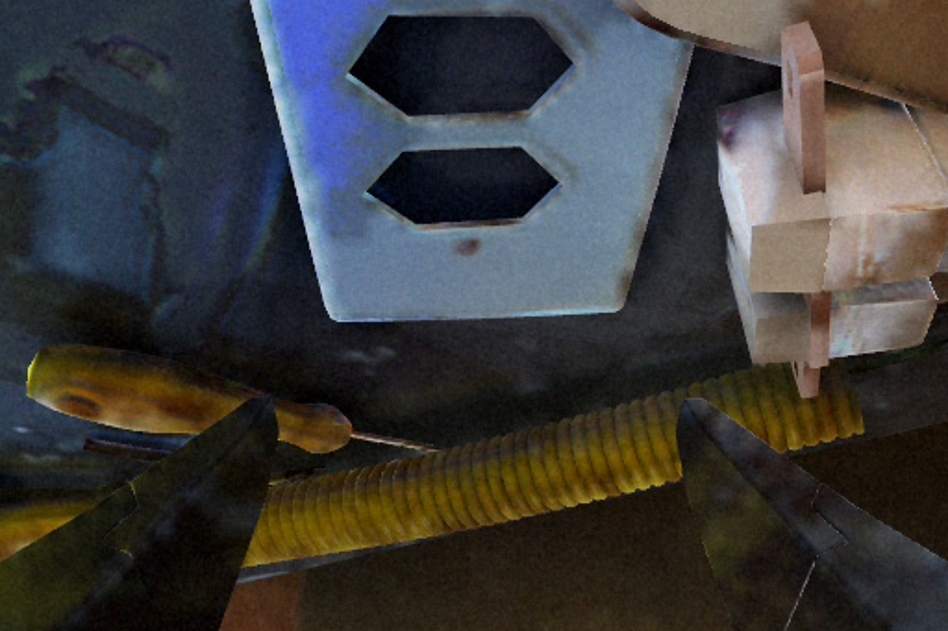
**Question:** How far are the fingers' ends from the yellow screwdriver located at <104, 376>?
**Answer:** 104 mm

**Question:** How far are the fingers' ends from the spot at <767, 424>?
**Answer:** 89 mm

